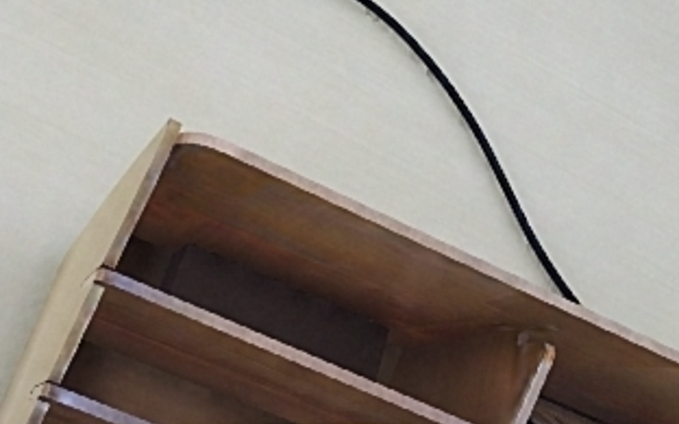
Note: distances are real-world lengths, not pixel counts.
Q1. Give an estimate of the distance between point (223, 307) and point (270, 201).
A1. About 53 mm apart.

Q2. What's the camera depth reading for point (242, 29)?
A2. 343 mm.

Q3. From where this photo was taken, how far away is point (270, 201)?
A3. 198 mm.

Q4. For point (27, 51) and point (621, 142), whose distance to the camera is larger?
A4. Point (621, 142).

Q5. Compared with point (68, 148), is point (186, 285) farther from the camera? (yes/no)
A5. no

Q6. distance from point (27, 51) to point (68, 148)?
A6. Best guess: 37 mm.

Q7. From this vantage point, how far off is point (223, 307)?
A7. The camera is 241 mm from point (223, 307).

